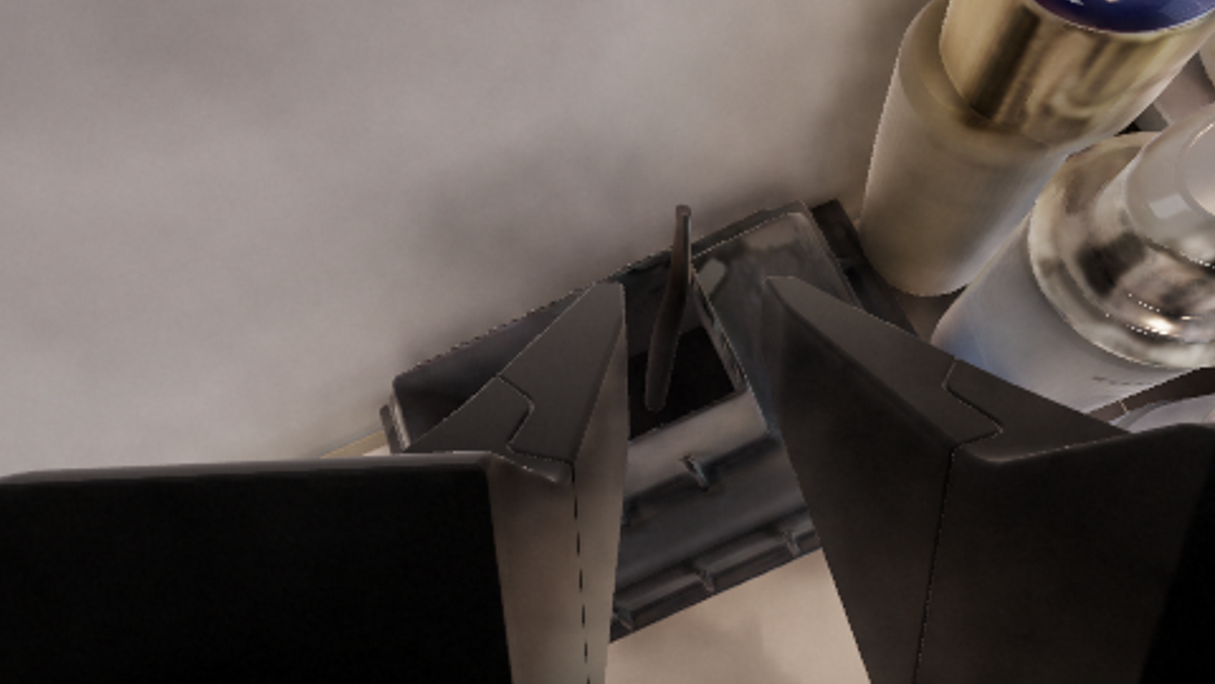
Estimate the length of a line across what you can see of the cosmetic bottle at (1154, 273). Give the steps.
True size ≈ 4.5 cm
Opposite edges: (1107, 139), (1189, 371)
Size in pixels = √((1189 − 1107)² + (371 − 139)²) = 246 px
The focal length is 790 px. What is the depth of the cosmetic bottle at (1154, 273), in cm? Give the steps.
Distance = focal length × true size ÷ size in pixels = 790 × 4.5 ÷ 246 = 14.5 cm
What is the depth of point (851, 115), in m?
0.223
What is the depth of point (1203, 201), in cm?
11.9
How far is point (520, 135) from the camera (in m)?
0.169
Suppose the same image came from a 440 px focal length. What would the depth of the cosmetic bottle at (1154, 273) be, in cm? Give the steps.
Distance = focal length × true size ÷ size in pixels = 440 × 4.5 ÷ 246 = 8.0 cm
